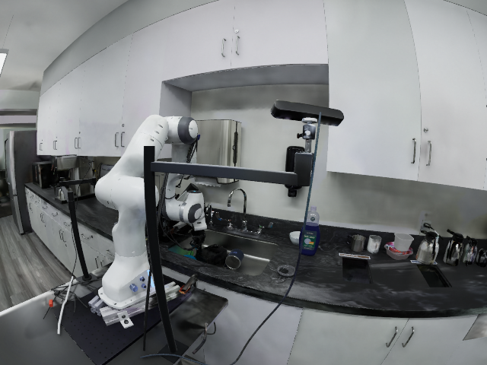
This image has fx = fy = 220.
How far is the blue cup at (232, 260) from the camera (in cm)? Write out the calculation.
Physical size ≈ 12.7 cm
Opposite edges: (229, 268), (239, 249)
Apparent size = √((239 - 229)² + (268 - 249)²) = 21 px
Distance = focal length · physical size / apparent size = 220 · 12.7 / 21 = 133.0 cm
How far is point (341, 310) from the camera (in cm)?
66.2
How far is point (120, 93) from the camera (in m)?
1.357
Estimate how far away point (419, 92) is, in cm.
67.7
